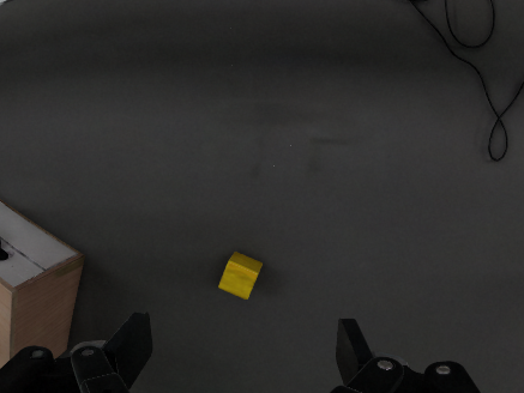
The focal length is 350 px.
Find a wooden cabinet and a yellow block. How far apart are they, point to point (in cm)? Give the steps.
Wooden cabinet: pixel (18, 265), depth ≈ 48.9 cm
Yellow block: pixel (238, 284), depth ≈ 52.3 cm
Difference in the image plane ≈ 36.9 cm
Depth difference = 52.3 − 48.9 = 3.4 cm
Straight-line distance = √(difference in the image plane² + depth difference²) = √(36.9² + 3.4²) = 37.1 cm
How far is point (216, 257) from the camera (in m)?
0.576
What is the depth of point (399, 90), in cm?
48.8
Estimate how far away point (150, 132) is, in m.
0.561
